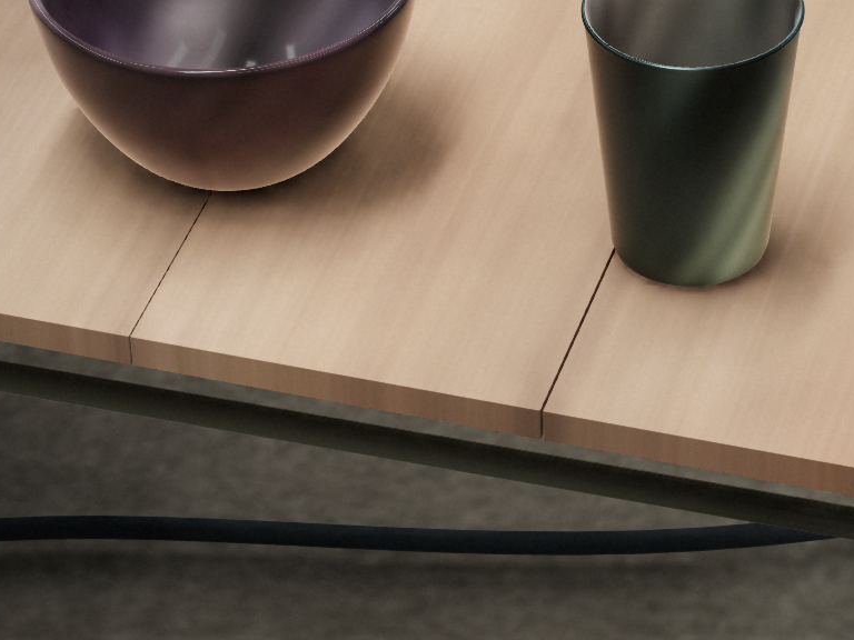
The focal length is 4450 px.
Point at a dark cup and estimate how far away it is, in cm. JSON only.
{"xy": [664, 60], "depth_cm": 155.5}
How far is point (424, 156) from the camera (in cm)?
161.6
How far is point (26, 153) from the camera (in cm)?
162.8
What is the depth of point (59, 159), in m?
1.62
